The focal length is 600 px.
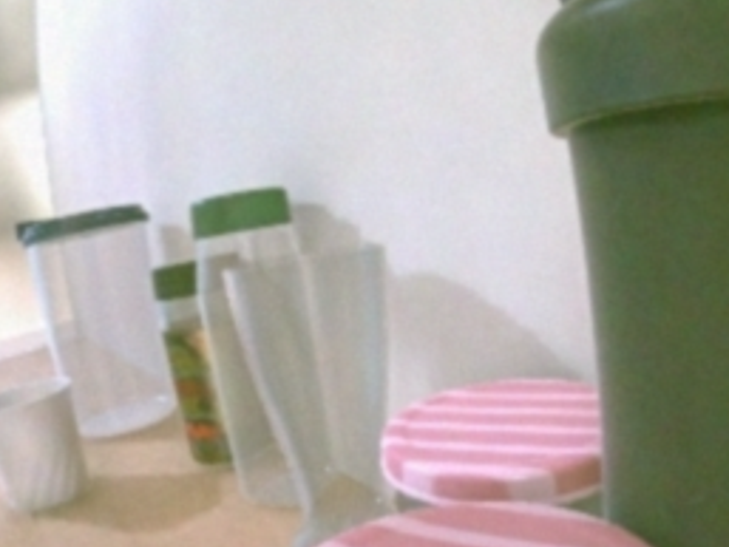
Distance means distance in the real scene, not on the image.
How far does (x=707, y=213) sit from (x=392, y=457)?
115 mm

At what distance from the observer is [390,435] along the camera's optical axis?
0.181 m

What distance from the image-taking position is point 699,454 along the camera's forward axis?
0.088 m

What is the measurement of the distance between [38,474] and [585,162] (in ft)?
1.342

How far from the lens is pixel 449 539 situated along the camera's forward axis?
0.379 ft

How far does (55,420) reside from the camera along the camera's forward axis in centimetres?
37.8

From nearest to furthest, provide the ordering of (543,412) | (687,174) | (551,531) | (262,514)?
(687,174)
(551,531)
(543,412)
(262,514)

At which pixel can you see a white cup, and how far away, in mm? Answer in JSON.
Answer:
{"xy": [38, 454], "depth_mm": 365}

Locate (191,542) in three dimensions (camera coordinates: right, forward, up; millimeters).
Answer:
(-101, 306, -150)

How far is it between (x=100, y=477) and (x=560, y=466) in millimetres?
400

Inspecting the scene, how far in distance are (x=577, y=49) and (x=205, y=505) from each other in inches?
13.71

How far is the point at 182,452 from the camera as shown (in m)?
0.460

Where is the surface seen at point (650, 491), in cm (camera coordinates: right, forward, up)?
(5.5, 9.9, -4.0)

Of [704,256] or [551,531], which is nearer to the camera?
[704,256]

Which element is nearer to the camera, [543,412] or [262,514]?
[543,412]

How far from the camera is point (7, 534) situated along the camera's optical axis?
0.335m

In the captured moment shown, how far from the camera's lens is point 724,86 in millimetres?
72

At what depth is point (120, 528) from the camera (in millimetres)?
332
